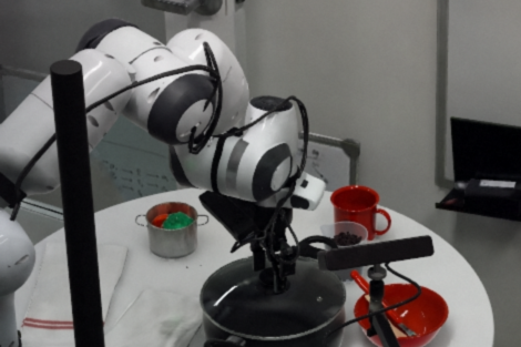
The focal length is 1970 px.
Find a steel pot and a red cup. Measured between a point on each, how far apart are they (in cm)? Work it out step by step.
Steel pot: pixel (163, 244), depth: about 358.6 cm
Red cup: pixel (360, 211), depth: about 359.8 cm
Difference across the image: about 36.3 cm
Depth difference = 359.8 - 358.6 = 1.2 cm
Straight-line distance = sqrt(difference across the image^2 + depth difference^2) = sqrt(36.3^2 + 1.2^2) = 36.3 cm
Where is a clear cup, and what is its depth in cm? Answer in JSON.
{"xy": [334, 227], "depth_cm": 355.8}
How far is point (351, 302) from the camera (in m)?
3.501
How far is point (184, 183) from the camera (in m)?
3.093
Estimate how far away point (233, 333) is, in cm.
323.6
